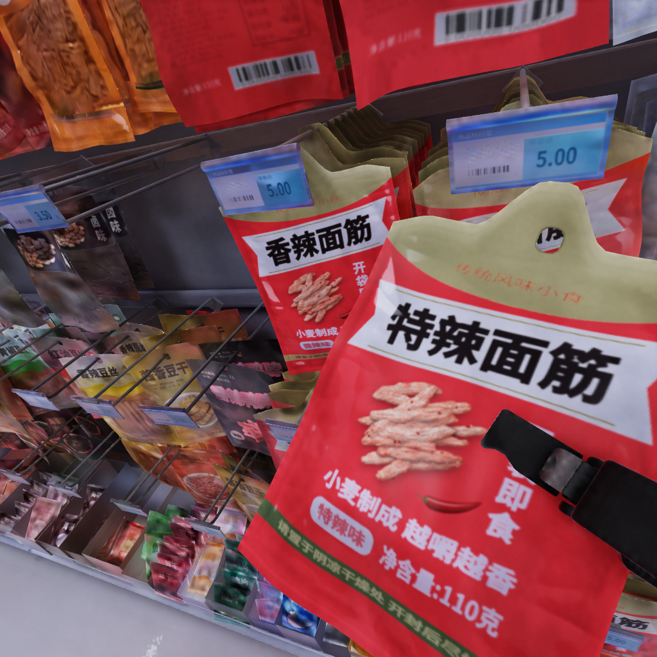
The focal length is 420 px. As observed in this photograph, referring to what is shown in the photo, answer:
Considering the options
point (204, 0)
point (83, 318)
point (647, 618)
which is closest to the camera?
point (204, 0)

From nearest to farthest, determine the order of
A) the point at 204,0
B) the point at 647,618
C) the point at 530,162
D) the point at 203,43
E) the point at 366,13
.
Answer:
1. the point at 530,162
2. the point at 366,13
3. the point at 204,0
4. the point at 203,43
5. the point at 647,618

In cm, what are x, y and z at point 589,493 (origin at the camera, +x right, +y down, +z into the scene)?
(9.8, 6.2, 15.7)

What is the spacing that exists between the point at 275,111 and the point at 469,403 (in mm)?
348

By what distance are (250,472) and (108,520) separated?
68.6cm

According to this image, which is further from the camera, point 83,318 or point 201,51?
point 83,318

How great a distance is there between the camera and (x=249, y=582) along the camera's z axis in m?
1.043

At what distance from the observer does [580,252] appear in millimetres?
218

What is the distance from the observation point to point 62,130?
2.081 ft

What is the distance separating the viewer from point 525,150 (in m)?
0.242

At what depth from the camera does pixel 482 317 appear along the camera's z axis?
0.228 m

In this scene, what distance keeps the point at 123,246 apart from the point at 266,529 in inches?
27.87

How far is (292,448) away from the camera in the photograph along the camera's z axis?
0.257 m

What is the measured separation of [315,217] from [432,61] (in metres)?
0.163

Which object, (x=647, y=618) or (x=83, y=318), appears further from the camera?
(x=83, y=318)

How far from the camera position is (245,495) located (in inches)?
37.68

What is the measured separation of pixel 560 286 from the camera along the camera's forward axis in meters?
0.218

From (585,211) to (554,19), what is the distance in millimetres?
153

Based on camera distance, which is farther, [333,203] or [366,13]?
[333,203]

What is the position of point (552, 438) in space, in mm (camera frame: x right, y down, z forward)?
(101, 50, 189)

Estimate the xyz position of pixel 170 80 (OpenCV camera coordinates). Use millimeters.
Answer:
(-155, -243, 412)

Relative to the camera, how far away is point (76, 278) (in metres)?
0.717

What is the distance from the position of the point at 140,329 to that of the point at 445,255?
801 millimetres
